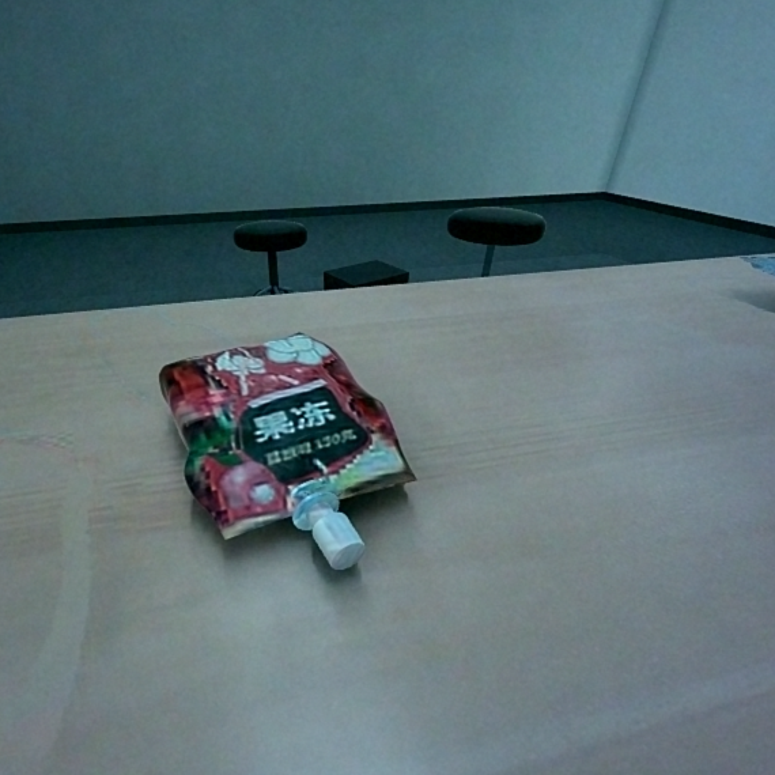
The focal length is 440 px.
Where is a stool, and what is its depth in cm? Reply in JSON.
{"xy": [522, 225], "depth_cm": 140.2}
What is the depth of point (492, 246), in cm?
156.7
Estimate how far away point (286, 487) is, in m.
0.170
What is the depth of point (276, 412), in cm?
19.0
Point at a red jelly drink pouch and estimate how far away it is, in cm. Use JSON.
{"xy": [237, 408], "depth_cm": 19.2}
